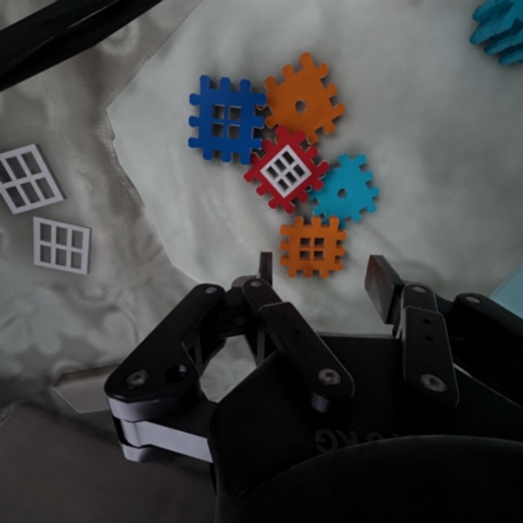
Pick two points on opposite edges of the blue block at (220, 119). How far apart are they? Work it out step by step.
Real size ≈ 4.7 cm
Edges: (190, 116), (264, 124)
Size in pixels = √((264 - 190)² + (124 - 116)²) = 74 px
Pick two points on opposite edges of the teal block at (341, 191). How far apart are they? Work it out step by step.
Real size ≈ 4.8 cm
Edges: (311, 208), (373, 174)
Size in pixels = √((373 - 311)² + (208 - 174)²) = 71 px
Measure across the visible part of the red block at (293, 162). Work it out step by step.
Real size ≈ 4.8 cm
Edges: (258, 194), (313, 145)
Size in pixels = √((313 - 258)² + (194 - 145)²) = 74 px
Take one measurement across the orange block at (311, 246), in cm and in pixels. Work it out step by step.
Real size ≈ 4.7 cm
Edges: (280, 246), (343, 246)
Size in pixels = 343 - 280 = 63 px
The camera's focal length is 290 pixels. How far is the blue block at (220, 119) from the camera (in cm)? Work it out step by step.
Distance from the camera = focal length × real size / size in pixels = 290 × 4.7 / 74 = 18.4 cm
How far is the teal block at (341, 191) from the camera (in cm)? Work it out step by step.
Distance from the camera = focal length × real size / size in pixels = 290 × 4.8 / 71 = 19.6 cm
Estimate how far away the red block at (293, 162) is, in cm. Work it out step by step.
Distance from the camera = focal length × real size / size in pixels = 290 × 4.8 / 74 = 18.8 cm
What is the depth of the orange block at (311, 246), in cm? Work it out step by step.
Distance from the camera = focal length × real size / size in pixels = 290 × 4.7 / 63 = 21.6 cm
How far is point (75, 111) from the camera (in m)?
0.181
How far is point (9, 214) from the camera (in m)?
0.202
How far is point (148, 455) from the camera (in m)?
0.079
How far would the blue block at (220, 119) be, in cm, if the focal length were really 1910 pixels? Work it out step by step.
Distance from the camera = focal length × real size / size in pixels = 1910 × 4.7 / 74 = 121.3 cm
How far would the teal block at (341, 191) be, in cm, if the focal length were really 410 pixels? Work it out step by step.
Distance from the camera = focal length × real size / size in pixels = 410 × 4.8 / 71 = 27.7 cm
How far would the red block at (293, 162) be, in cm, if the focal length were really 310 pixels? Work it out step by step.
Distance from the camera = focal length × real size / size in pixels = 310 × 4.8 / 74 = 20.1 cm
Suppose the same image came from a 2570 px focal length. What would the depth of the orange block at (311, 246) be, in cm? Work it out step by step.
Distance from the camera = focal length × real size / size in pixels = 2570 × 4.7 / 63 = 191.7 cm
